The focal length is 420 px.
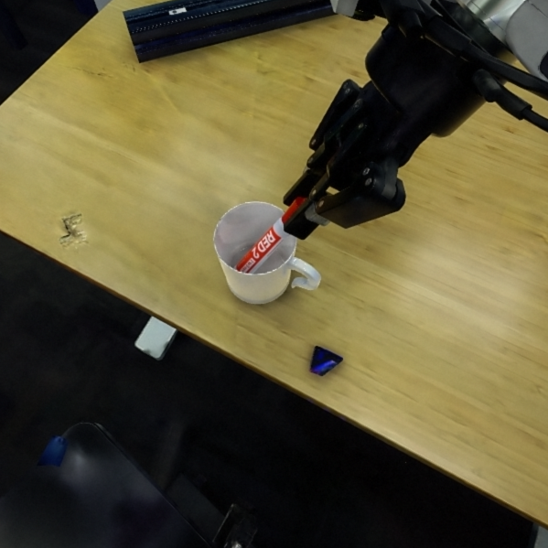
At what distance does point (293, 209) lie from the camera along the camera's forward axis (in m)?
0.34

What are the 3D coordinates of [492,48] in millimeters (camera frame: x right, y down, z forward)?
(114, -118, 220)

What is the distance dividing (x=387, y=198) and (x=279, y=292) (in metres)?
0.18

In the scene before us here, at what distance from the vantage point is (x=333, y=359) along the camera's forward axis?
39.0cm

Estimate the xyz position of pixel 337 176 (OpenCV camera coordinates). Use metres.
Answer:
(0.044, -0.069, 0.292)

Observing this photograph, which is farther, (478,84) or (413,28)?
(478,84)

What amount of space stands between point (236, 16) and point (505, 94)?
0.46m

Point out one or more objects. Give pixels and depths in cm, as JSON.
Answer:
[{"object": "black rail", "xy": [263, 0], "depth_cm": 54.6}, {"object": "black blue wedge", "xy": [323, 366], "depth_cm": 38.7}]

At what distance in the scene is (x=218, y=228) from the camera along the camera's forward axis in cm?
37.0

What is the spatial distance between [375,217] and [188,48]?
1.438ft

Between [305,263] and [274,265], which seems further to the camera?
[274,265]

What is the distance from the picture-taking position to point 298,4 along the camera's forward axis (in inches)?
22.36

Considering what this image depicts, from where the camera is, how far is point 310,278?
14.26 inches

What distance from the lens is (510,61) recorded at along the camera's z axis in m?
0.23

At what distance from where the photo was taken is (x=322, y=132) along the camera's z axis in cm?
33.4

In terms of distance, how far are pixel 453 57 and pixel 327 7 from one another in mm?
448

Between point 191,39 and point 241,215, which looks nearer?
point 241,215

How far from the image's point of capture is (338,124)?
30.4 centimetres
